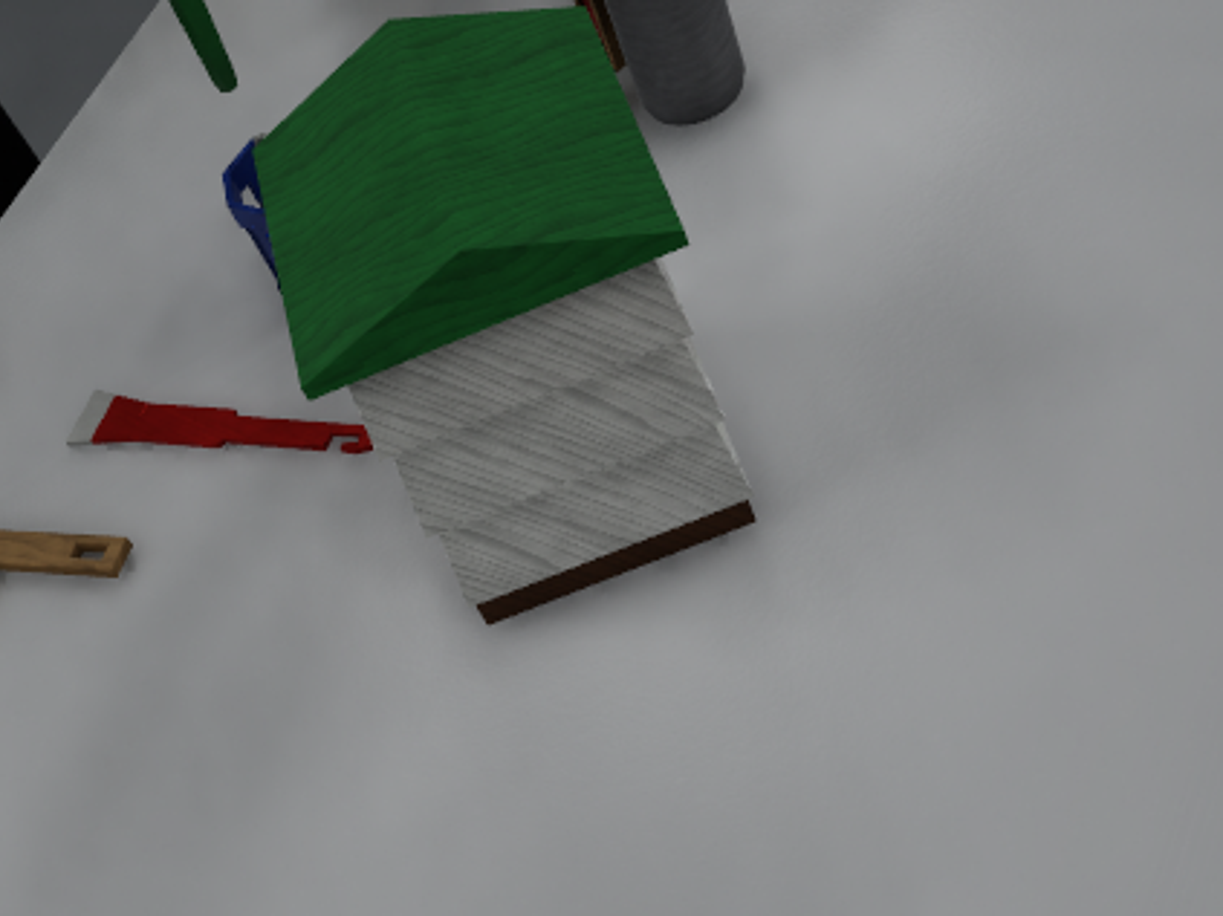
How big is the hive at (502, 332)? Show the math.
True size ≈ 19.2 cm
Opposite edges: (382, 23), (599, 583)
Size in the image = sqrt((599 - 382)^2 + (583 - 23)^2) = 601 px
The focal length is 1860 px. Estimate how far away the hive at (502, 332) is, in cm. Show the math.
Depth = focal length * true size / size in the image = 1860 * 19.2 / 601 = 59.4 cm
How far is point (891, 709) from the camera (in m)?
0.555
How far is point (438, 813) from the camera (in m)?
0.588
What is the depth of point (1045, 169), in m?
0.662
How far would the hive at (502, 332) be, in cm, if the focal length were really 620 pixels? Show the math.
Depth = focal length * true size / size in the image = 620 * 19.2 / 601 = 19.8 cm
